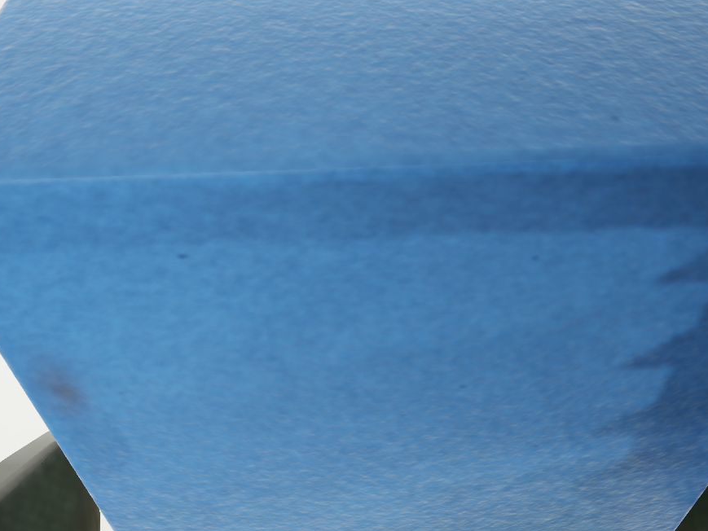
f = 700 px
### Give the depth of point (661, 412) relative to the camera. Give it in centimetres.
4.9

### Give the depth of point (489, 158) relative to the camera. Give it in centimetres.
3.2

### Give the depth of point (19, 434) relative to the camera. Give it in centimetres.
19.3

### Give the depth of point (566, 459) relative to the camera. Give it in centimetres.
5.3

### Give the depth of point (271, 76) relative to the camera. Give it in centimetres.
3.7

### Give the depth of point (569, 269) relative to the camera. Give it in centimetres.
3.8

